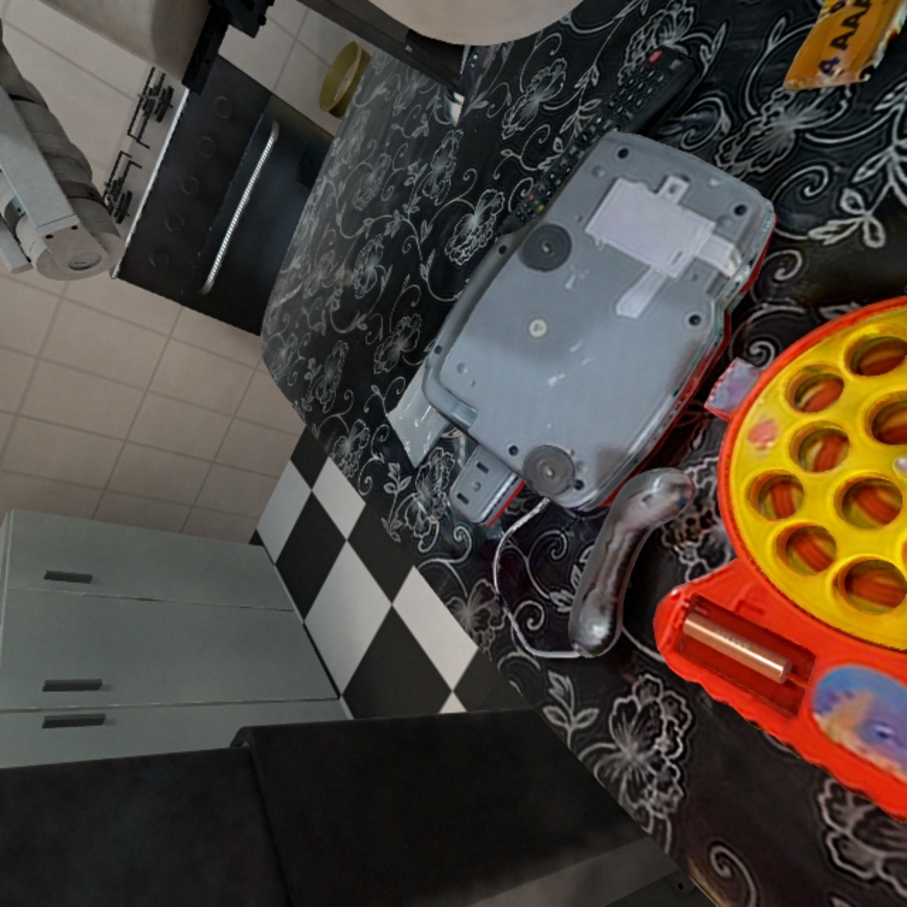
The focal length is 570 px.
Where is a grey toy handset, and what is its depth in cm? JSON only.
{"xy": [662, 498], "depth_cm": 27.9}
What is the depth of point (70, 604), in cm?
149.4
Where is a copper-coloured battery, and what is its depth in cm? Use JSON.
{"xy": [719, 635], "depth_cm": 24.9}
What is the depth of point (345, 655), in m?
1.73
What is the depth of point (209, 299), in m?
1.34
